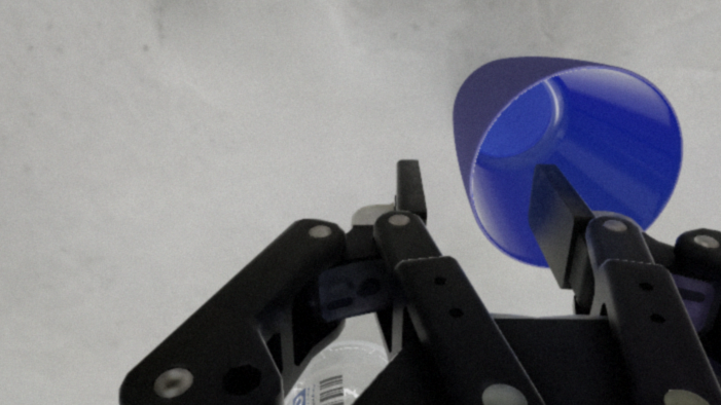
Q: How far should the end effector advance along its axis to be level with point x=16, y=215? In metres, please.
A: 0.064 m
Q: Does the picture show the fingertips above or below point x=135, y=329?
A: above
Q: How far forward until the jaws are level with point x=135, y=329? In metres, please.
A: 0.068 m
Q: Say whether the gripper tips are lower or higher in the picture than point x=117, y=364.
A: higher
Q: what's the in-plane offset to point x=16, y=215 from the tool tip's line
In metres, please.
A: left by 0.201 m, down by 0.047 m
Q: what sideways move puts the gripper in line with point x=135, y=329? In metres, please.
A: left by 0.158 m
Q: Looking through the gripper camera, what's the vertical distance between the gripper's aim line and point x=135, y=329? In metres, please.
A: down by 0.117 m
